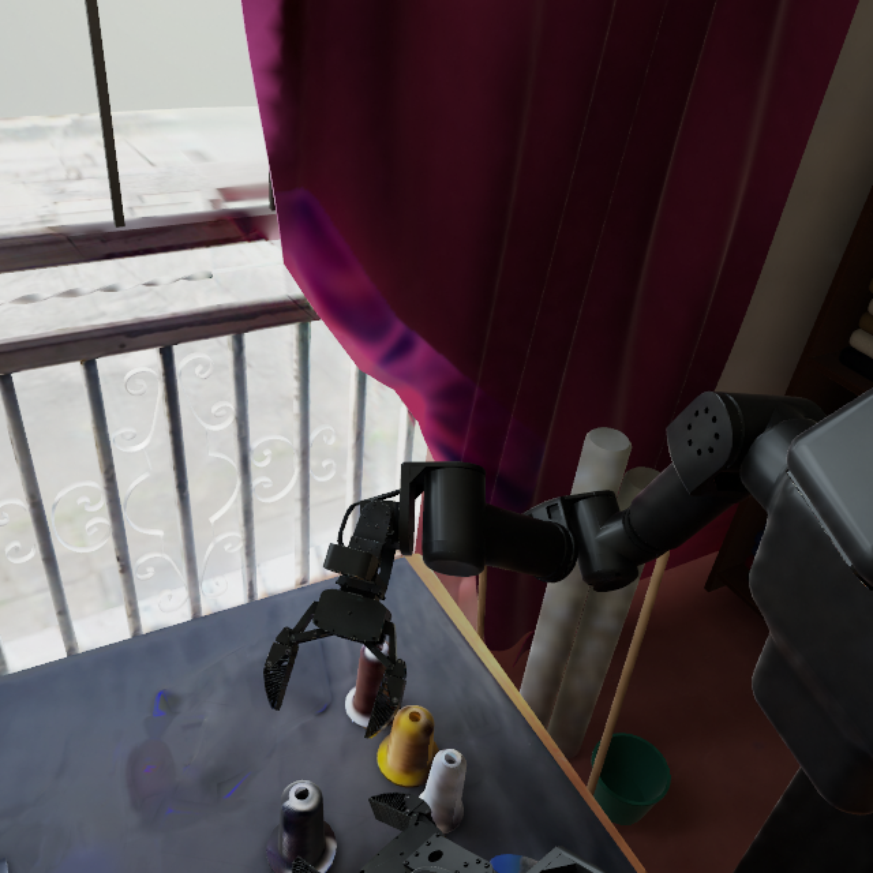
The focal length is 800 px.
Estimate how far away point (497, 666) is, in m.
1.201
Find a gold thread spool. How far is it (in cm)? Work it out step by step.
Pixel: (416, 729)
Endpoints: (395, 784), (424, 708)
Apparent span = sqrt((424 - 395)^2 + (784 - 708)^2) = 81 px
Real span: about 10.5 cm
Distance = focal length * real span / apparent span = 800 * 10.5 / 81 = 103.7 cm
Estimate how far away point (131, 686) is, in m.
1.106
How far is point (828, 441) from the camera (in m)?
0.640
